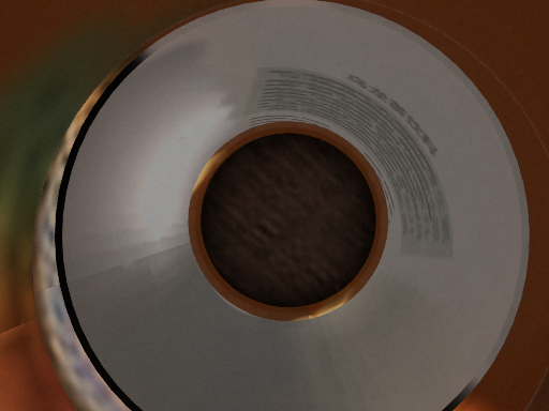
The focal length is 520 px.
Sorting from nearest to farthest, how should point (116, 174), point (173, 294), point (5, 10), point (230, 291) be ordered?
point (5, 10), point (116, 174), point (173, 294), point (230, 291)

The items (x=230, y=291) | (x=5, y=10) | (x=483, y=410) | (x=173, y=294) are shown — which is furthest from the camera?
(x=230, y=291)

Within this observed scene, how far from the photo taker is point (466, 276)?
0.09 metres

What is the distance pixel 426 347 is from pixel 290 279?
0.302ft

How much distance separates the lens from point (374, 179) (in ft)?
0.56

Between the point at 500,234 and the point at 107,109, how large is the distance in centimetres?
5.9

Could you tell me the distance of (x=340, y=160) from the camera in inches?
7.04

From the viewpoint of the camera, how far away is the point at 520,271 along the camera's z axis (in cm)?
6.9

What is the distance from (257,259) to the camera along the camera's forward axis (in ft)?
0.58

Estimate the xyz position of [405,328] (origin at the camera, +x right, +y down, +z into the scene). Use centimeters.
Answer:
(2.6, 2.4, 10.2)

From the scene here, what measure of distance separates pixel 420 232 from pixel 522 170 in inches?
2.07

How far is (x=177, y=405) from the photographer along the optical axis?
7.6cm

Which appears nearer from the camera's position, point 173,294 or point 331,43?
point 331,43

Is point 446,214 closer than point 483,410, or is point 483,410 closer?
point 483,410

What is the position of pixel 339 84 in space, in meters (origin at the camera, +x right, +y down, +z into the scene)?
(0.013, -0.025, 0.105)

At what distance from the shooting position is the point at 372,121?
0.392 feet

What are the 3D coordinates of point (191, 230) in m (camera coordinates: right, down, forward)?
(-0.027, 0.008, 0.168)

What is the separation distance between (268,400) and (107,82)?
0.06 meters

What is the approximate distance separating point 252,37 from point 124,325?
50 mm

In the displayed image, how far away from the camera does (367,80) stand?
0.313ft

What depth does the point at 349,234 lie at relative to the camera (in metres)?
0.18

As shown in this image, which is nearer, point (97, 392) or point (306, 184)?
point (97, 392)

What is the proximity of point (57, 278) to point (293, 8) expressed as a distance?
0.05 meters
